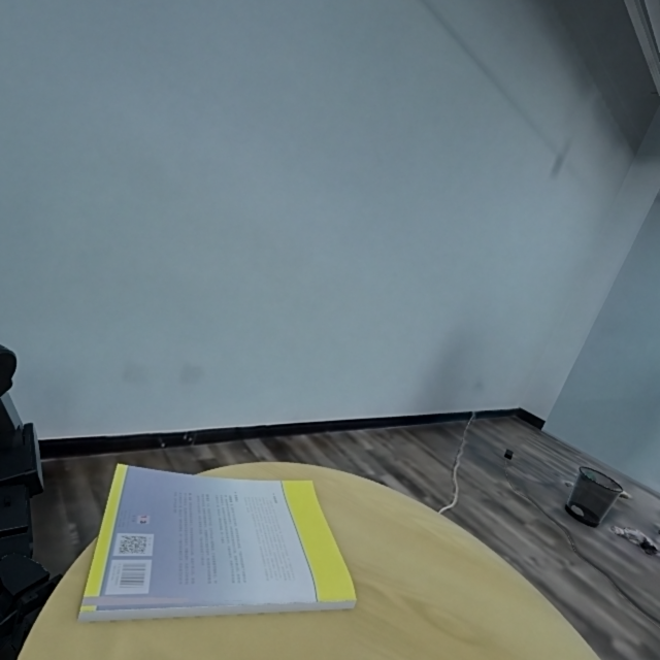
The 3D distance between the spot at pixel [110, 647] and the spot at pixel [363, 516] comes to 35.4 centimeters.
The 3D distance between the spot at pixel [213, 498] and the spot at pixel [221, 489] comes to 2.1 centimeters.
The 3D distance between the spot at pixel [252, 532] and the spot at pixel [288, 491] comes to 10.1 centimeters.
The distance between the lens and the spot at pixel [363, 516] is 59.6 centimeters.
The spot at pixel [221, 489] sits 52.8 centimeters from the camera.
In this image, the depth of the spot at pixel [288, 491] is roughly 56.5 centimeters.
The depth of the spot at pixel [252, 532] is 47.0 centimeters.
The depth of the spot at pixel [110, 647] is 32.4 centimeters.
